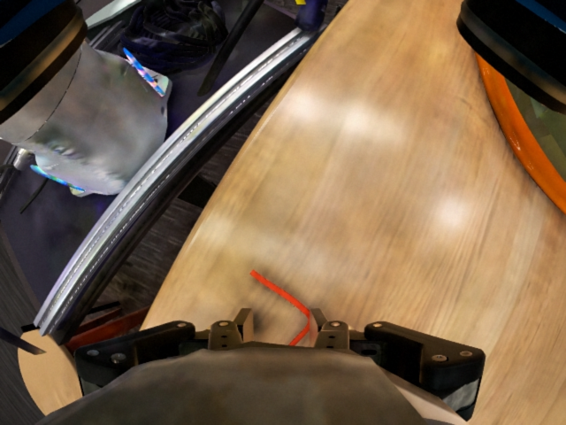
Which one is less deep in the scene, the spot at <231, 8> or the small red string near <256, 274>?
the small red string near <256, 274>
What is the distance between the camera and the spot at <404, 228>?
16.5 centimeters
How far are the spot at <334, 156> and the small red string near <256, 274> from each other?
8.8 centimeters
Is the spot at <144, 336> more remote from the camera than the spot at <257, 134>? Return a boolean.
false
